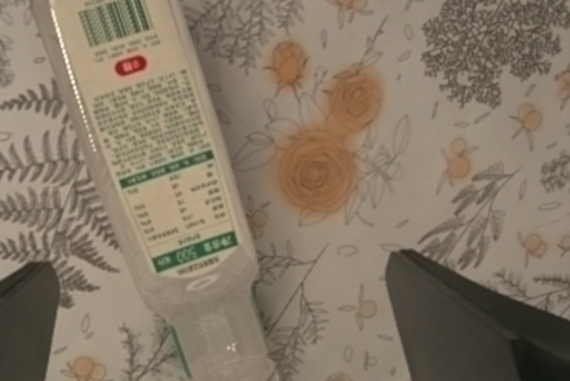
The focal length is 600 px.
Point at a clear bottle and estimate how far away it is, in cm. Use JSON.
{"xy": [165, 221], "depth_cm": 24.6}
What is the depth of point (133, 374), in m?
0.304
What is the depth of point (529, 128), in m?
0.322
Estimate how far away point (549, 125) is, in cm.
32.3
